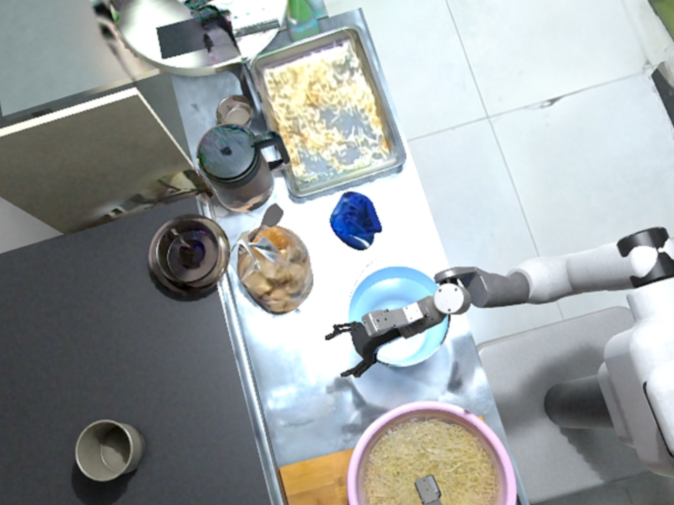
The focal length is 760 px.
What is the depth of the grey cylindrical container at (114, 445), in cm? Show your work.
Physical size ≈ 15.9 cm
Edge pixels: (75, 450), (146, 450)
Size in the image = 146 − 75 = 71 px
Depth = focal length × physical size / size in the image = 760 × 15.9 / 71 = 170.2 cm
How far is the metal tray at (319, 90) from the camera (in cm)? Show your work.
Physical size ≈ 39.6 cm
Edge pixels: (303, 38), (350, 182)
Size in the image = √((350 − 303)² + (182 − 38)²) = 151 px
Depth = focal length × physical size / size in the image = 760 × 39.6 / 151 = 199.3 cm
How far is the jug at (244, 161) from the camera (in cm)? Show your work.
Physical size ≈ 19.3 cm
Edge pixels: (210, 182), (283, 138)
Size in the image = √((283 − 210)² + (182 − 138)²) = 85 px
Depth = focal length × physical size / size in the image = 760 × 19.3 / 85 = 172.6 cm
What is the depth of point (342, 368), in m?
1.791
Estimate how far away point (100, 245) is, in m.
1.877
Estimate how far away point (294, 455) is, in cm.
175.5
